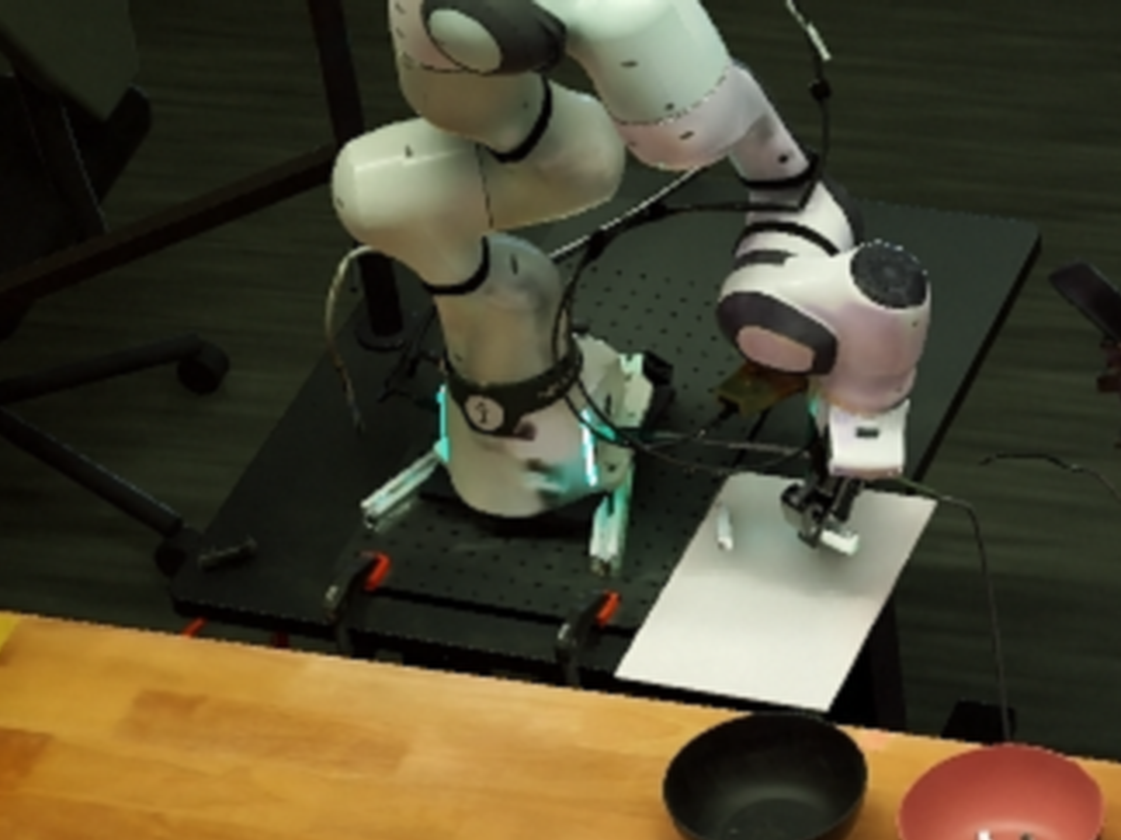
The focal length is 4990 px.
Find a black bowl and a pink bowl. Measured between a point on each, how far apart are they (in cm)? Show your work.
Black bowl: at (740, 810), depth ≈ 419.5 cm
Pink bowl: at (931, 838), depth ≈ 412.4 cm
Offset in the image plane ≈ 16.0 cm
Depth offset = 419.5 - 412.4 = 7.1 cm
Straight-line distance = sqrt(offset in the image plane^2 + depth offset^2) = sqrt(16.0^2 + 7.1^2) = 17.5 cm
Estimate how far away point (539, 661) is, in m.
4.43
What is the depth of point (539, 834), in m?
4.20
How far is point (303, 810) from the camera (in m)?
4.26
